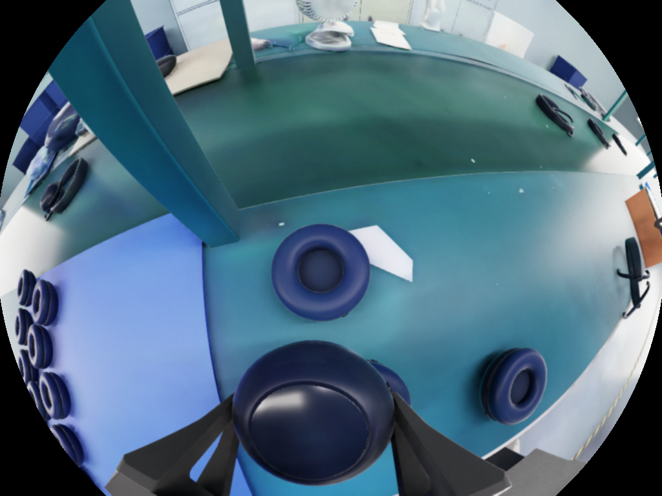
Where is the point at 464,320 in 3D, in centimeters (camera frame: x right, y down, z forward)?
(13.7, 7.5, 20.2)

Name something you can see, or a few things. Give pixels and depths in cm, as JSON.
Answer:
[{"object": "dark navy ear cup", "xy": [278, 403], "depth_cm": 7.6}]

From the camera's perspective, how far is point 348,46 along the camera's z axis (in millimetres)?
393

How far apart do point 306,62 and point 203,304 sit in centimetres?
49.9

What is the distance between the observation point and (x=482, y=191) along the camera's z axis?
0.257 m

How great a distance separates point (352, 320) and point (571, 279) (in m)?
0.350

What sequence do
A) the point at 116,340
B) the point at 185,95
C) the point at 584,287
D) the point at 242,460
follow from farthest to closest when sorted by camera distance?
the point at 185,95 → the point at 584,287 → the point at 116,340 → the point at 242,460

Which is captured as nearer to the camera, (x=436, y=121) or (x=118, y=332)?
(x=118, y=332)

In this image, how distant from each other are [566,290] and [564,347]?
83 millimetres

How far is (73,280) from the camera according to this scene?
20.4 cm

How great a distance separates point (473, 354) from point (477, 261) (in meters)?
0.103

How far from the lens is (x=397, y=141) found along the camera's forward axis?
0.955ft

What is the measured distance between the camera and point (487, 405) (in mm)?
146

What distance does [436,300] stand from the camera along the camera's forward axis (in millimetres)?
210

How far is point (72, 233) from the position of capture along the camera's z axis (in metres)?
0.246

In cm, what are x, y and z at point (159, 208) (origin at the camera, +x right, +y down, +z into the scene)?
(-23.9, -5.5, 25.6)

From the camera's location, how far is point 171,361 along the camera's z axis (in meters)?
0.181

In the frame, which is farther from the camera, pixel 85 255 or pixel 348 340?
pixel 85 255
